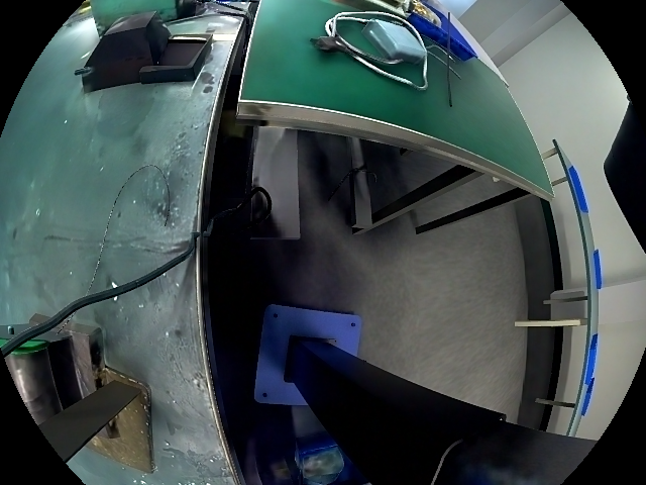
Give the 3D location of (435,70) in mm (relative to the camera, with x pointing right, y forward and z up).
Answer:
(240, 363, 367)

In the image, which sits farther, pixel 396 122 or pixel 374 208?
pixel 374 208

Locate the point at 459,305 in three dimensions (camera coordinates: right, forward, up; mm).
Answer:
(854, 1252, -394)

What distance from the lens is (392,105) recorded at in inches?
10.68

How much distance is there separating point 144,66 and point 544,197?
1019mm

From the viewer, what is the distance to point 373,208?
115.3 cm

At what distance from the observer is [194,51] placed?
0.619 feet

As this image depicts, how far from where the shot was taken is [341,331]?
935 millimetres

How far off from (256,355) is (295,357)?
169mm

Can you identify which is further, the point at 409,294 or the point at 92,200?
the point at 409,294

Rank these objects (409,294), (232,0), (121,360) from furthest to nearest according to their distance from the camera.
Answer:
(409,294) → (232,0) → (121,360)

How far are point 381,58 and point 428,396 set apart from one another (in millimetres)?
602

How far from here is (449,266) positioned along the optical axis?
1274 millimetres

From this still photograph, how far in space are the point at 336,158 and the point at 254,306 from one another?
0.81 m

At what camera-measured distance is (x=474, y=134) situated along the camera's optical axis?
34.6 centimetres

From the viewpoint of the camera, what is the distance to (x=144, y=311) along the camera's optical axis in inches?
5.67

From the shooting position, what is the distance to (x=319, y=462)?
27.37 inches

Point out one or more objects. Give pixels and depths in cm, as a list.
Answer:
- black cord (171, 263): 13.6 cm
- iron holder stand (136, 418): 11.2 cm
- blue-grey block (399, 49): 28.1 cm
- white-grey cord (328, 31): 26.2 cm
